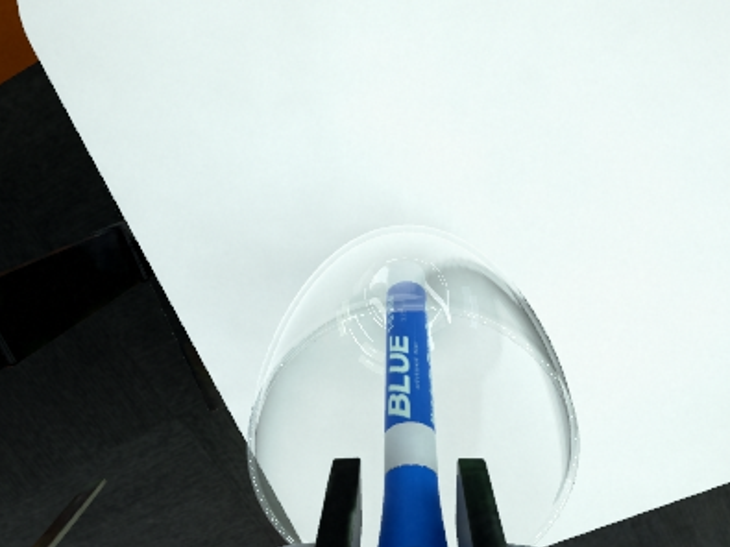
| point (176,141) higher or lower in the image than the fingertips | higher |
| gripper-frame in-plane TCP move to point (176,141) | left 10 centimetres, up 8 centimetres |
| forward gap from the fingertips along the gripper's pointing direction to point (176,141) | 11 centimetres |
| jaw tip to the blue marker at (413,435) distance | 2 centimetres |
